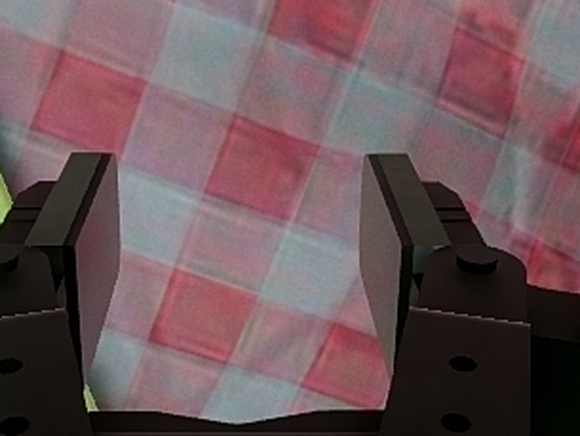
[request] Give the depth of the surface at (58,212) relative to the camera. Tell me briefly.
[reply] Around 13.2 cm.
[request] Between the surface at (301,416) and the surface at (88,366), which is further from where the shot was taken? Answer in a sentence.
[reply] The farther one is the surface at (88,366).
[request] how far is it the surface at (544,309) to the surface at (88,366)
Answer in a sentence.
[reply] It comes to 6.2 cm.
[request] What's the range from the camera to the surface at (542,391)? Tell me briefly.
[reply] Roughly 11.6 cm.
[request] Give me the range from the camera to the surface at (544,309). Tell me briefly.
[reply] Roughly 11.9 cm from the viewpoint.
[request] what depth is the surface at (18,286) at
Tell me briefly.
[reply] Estimated at 11.1 cm.
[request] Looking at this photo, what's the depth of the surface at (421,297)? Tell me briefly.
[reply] Roughly 11.0 cm from the viewpoint.
